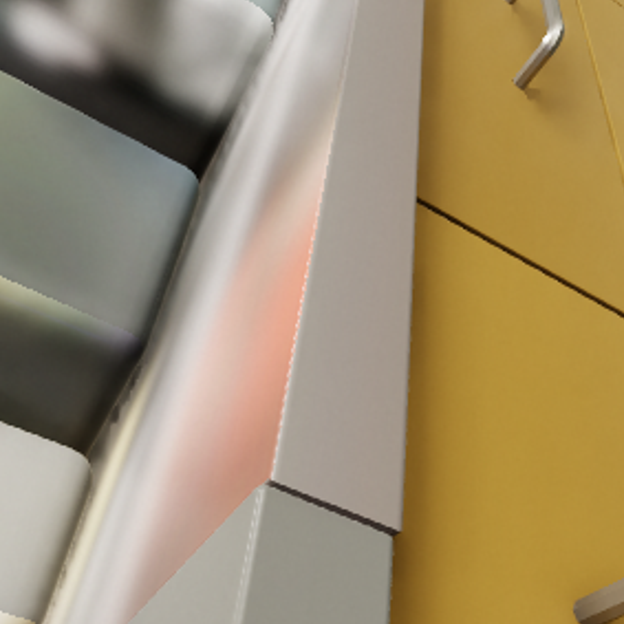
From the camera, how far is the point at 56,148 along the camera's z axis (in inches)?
26.11

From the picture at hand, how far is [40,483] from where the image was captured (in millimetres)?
496

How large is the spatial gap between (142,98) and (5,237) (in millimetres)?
232

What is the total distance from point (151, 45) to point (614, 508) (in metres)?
0.593

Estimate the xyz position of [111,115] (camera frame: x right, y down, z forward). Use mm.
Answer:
(-193, -184, 762)

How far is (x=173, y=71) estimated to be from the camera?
28.51 inches

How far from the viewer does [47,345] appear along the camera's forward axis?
22.64 inches

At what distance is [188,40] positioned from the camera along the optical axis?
2.307ft

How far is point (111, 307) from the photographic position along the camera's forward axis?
58.3cm

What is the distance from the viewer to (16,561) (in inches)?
17.94

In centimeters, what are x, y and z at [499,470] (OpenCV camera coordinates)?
(6.4, 5.5, 25.1)

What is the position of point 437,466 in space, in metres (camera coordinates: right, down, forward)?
(0.040, 0.050, 0.238)

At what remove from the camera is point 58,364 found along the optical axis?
58.9 cm

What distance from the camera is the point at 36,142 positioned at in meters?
0.656
